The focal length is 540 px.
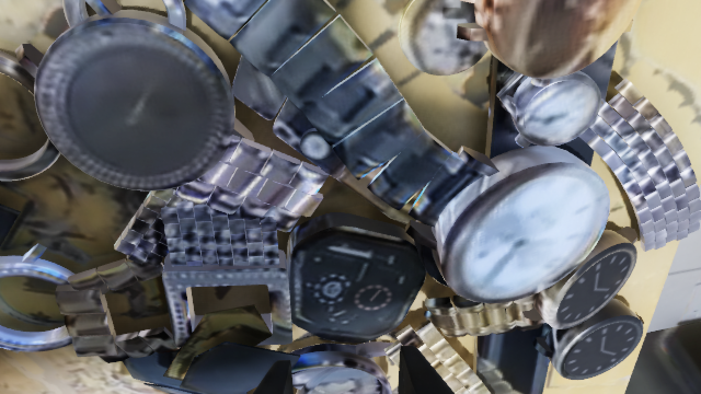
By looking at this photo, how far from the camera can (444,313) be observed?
174 mm

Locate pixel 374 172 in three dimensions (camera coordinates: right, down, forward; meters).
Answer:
(0.006, -0.007, 0.145)

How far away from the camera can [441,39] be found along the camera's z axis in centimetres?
12.5

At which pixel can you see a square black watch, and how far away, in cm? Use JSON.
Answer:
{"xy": [372, 262], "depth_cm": 15.9}

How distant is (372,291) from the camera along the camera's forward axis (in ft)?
0.550

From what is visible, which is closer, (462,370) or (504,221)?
(504,221)

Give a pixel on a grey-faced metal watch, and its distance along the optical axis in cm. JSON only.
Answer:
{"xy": [99, 106], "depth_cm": 11.7}

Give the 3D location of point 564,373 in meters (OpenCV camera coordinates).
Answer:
(0.077, 0.063, 0.193)

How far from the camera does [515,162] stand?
0.130 m

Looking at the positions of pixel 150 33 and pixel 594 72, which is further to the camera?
pixel 594 72

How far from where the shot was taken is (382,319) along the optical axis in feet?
0.579

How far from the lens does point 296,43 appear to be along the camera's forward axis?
0.374 feet

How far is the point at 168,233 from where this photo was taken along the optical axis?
0.471ft

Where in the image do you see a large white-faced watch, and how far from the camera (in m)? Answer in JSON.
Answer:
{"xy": [547, 205], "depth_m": 0.136}

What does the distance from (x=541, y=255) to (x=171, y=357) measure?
0.123m

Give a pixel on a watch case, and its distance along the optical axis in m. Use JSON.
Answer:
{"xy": [53, 276], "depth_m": 0.153}

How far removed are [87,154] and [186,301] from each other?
0.052 m

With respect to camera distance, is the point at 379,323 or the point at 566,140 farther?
the point at 379,323

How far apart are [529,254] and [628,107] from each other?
44 mm

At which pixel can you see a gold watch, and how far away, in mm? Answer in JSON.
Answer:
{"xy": [556, 311], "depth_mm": 162}

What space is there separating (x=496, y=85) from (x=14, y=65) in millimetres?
108

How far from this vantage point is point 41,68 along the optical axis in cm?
11.1
